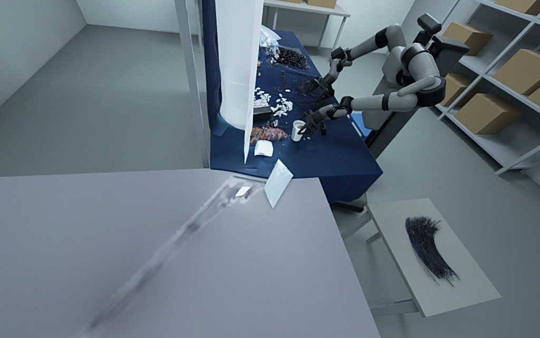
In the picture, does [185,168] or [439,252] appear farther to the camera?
[185,168]

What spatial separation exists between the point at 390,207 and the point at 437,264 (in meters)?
0.295

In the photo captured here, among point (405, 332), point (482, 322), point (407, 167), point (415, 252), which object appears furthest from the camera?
point (407, 167)

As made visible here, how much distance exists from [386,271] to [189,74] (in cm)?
172.3

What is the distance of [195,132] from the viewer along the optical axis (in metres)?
2.048

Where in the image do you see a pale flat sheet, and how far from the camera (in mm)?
(281,179), 890 mm

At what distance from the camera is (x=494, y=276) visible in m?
1.557

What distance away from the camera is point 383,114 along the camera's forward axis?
3.739ft

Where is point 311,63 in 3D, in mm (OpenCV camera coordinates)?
(358, -913, 1734)

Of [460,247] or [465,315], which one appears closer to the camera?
[460,247]

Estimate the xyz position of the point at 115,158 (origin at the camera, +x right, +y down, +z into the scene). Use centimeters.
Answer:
(-131.4, -8.8, 171.0)

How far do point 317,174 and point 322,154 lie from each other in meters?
0.142

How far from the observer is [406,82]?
905 millimetres

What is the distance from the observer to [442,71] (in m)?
0.960

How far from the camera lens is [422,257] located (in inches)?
34.91

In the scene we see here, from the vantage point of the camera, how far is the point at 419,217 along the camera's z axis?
1.035 m

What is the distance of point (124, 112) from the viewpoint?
6.808 feet

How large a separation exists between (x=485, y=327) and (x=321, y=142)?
1664mm

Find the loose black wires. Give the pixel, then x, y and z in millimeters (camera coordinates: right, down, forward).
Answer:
(434,260), at (730, 404, 892)
